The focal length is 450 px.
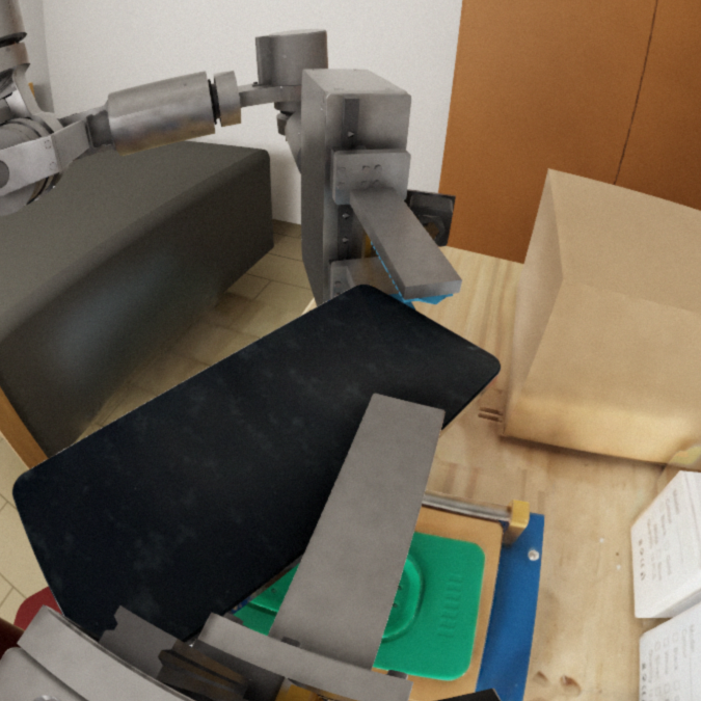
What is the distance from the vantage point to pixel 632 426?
1.240ft

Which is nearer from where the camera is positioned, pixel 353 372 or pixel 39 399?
pixel 353 372

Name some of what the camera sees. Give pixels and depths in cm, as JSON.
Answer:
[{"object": "large brown carton", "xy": [636, 297], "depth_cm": 29.6}]

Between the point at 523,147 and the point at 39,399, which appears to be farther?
the point at 523,147

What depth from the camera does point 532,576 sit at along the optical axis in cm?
24.9

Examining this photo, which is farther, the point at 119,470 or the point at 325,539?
the point at 119,470

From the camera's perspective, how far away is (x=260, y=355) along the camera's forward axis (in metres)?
0.16

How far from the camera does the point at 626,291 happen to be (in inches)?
11.88

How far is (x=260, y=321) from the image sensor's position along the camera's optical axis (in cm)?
184.9

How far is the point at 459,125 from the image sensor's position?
1320mm

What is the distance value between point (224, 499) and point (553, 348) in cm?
31.2

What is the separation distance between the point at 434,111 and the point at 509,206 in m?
0.71

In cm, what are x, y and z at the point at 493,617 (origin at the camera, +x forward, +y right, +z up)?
(23.1, 8.1, -16.3)

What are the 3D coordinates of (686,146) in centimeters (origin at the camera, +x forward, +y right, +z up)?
(105.5, 107.6, 61.9)

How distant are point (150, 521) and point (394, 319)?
116 mm

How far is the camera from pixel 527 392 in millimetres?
393

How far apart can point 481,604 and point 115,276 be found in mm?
1445

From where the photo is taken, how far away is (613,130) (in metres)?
1.13
